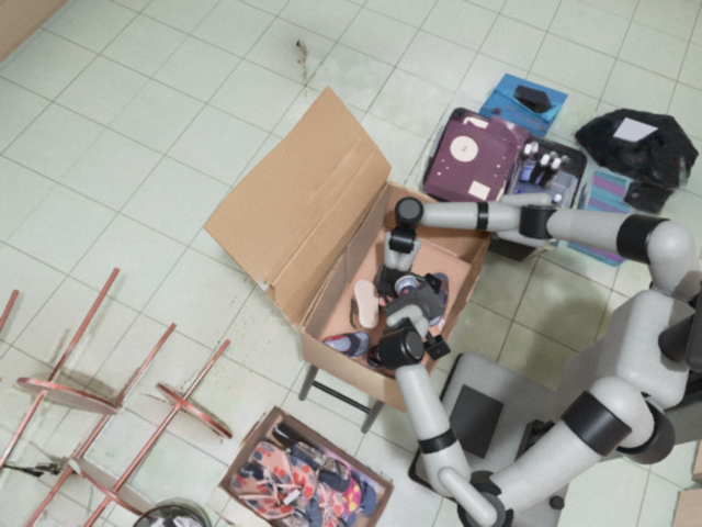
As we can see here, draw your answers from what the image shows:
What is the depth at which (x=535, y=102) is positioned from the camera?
2.437 metres

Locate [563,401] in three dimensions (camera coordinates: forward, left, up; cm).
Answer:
(121.8, -46.9, -30.4)

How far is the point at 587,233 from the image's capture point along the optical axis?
1076mm

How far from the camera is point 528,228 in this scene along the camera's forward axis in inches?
45.72

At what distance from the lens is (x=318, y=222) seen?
1213 mm

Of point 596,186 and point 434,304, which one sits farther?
point 596,186

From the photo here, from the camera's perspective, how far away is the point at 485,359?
76.56 inches

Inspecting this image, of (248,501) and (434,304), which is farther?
(248,501)

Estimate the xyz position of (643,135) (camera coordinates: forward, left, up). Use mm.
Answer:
(2397, -1271, 556)

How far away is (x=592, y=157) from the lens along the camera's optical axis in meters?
2.515

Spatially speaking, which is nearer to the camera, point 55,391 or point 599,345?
point 599,345

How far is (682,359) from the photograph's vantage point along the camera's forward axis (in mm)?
910

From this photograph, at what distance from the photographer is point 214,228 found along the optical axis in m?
1.042

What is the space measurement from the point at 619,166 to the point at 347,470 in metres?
1.755

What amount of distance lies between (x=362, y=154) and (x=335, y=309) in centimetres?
43.1

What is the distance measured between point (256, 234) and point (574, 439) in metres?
0.680

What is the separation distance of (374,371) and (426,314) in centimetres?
23.1
